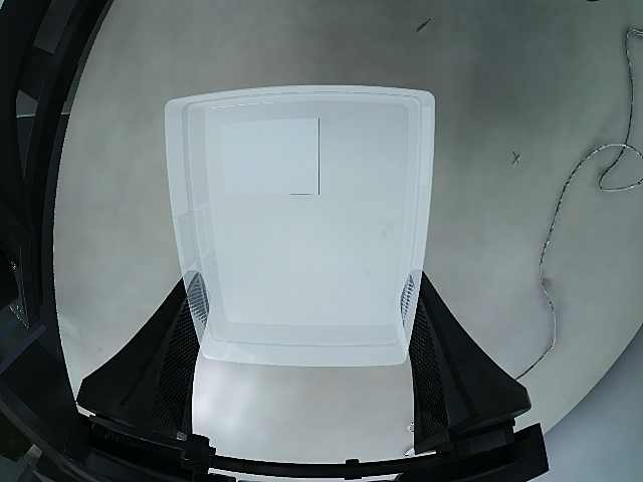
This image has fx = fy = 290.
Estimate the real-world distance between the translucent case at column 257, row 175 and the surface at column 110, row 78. Roughly 170 millimeters
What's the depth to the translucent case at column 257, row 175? Roughly 88 millimeters
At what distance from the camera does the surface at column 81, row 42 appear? Roughly 141 millimeters
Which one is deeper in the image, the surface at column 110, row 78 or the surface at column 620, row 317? The surface at column 620, row 317
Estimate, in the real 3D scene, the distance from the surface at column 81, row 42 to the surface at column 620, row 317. Roughly 638 millimeters
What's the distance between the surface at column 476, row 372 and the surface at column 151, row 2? Roughly 266 millimeters
